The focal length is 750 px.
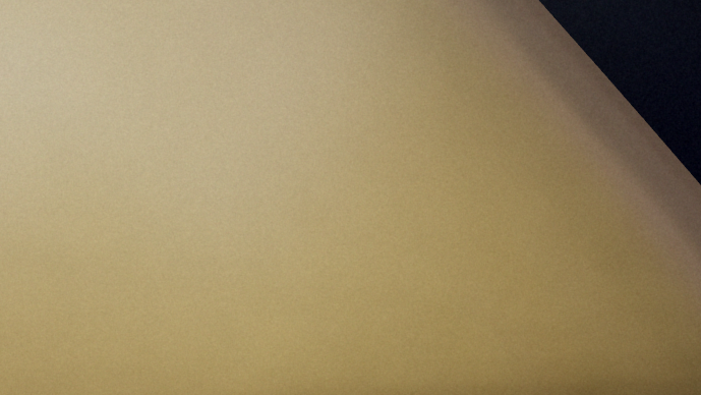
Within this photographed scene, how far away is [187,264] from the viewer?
0.135 metres

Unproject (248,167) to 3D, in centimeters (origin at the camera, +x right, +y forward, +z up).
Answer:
(-1.8, 13.4, 0.5)

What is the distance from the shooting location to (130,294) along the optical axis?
0.135 meters

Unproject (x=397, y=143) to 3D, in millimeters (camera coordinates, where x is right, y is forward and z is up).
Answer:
(8, 135, 10)

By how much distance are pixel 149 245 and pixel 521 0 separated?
0.079 m

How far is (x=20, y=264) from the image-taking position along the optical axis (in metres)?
0.134

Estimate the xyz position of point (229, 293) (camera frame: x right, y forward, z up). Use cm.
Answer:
(-2.2, 13.6, -1.7)

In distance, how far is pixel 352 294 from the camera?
136mm

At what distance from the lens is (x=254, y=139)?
134mm

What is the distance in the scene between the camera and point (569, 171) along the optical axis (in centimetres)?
13.6

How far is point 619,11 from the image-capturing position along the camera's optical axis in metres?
1.281

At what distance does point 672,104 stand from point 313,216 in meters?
1.296

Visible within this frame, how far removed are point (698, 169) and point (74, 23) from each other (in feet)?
4.391

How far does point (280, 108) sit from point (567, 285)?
0.200ft

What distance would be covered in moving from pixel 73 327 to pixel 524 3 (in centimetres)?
9.9

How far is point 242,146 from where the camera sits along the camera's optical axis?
134 millimetres

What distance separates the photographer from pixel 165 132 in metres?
0.134
